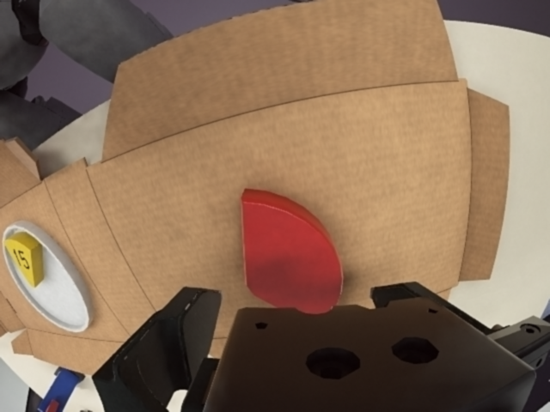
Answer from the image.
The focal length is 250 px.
<question>depth from camera for the round tray at (67, 287)
Report lengths in m.</question>
<answer>0.15</answer>
<question>how far is it the point at (419, 141) to the point at (478, 161)
Report lengths in m.</question>
<answer>0.04</answer>
<question>I'm trying to tell which is farther from the camera, the point at (36, 92) or the red slice at (277, 263).</question>
<answer>point at (36, 92)</answer>
<question>Give me the range from the camera to the yellow slice at (28, 247). Report lengths in m.</question>
<answer>0.12</answer>
<question>What's the distance to the point at (419, 141) from the camera position (m)?</question>
<answer>0.11</answer>
<question>Give the depth of the point at (82, 93) relative to the camera. Report lengths in m.</question>
<answer>0.78</answer>
